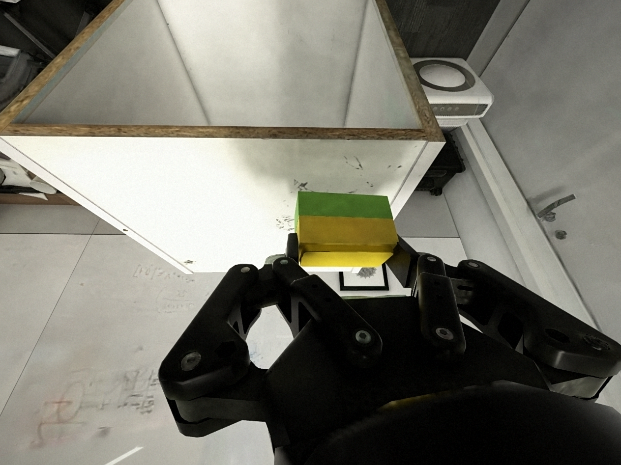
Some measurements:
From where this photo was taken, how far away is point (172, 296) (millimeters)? 1163 mm
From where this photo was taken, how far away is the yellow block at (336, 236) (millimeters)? 139 mm
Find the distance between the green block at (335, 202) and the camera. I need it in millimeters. 152 mm
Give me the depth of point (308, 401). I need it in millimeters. 57 mm
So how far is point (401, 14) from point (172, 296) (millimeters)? 1866 mm
